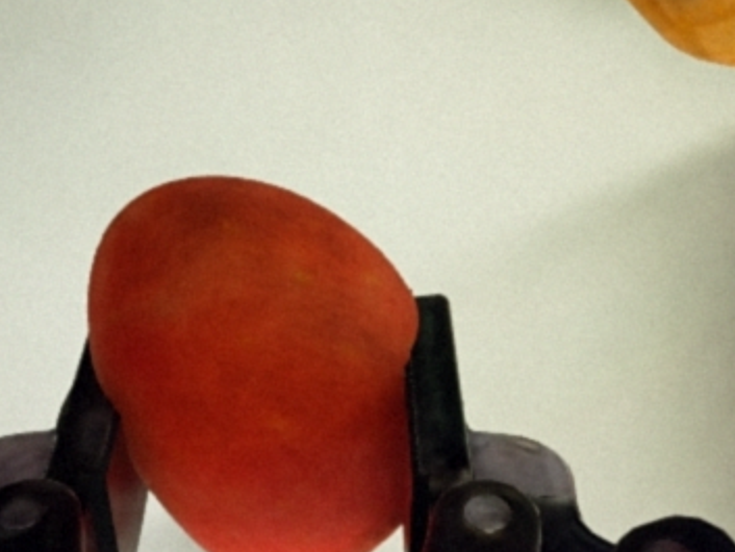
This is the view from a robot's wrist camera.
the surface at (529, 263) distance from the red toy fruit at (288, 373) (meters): 0.254
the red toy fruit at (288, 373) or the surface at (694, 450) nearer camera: red toy fruit at (288, 373)
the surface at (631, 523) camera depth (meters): 0.453
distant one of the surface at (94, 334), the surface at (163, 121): surface at (163, 121)
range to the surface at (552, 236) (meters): 0.374
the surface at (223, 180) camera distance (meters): 0.147
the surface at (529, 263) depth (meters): 0.378
